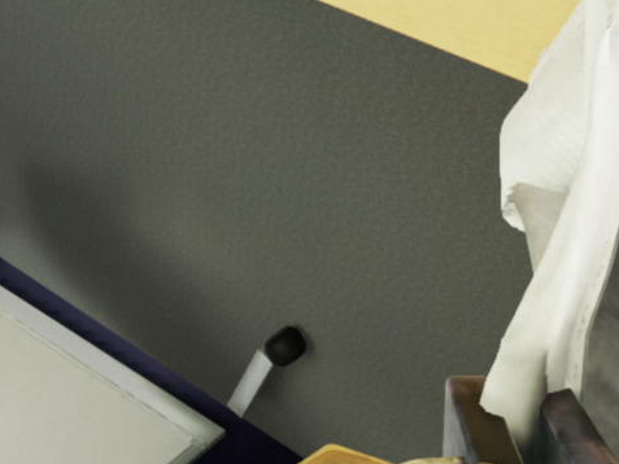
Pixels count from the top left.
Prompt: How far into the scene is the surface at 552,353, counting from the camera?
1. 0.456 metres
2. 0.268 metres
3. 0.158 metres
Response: 3

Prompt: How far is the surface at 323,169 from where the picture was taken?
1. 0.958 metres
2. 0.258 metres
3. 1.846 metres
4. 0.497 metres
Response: 3

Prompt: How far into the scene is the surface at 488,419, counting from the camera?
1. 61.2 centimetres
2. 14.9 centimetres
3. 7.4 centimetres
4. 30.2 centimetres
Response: 2

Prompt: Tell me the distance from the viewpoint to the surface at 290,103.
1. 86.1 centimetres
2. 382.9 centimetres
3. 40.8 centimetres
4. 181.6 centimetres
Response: 4

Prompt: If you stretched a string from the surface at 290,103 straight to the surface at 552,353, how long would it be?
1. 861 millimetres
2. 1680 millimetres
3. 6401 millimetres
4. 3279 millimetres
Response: 2

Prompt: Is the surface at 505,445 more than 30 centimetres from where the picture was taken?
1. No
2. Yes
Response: 1

